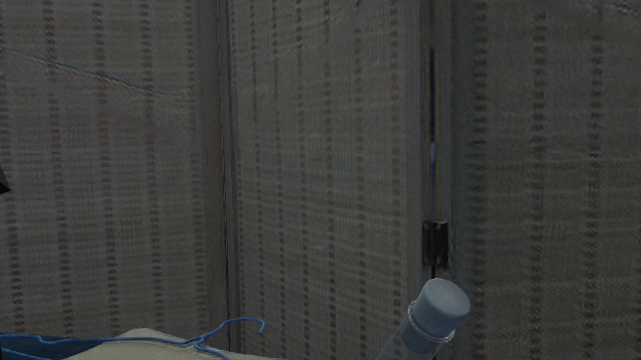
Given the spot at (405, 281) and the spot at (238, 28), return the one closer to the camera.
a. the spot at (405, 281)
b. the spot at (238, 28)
a
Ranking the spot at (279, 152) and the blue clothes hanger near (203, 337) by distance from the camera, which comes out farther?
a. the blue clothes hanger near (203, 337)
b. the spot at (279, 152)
b
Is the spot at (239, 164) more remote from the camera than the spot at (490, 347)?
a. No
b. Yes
b
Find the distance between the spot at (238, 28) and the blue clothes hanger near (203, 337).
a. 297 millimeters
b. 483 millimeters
b
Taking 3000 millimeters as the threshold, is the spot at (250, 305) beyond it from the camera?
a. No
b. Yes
a
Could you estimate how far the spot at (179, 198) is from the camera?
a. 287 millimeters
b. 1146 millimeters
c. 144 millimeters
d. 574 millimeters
b
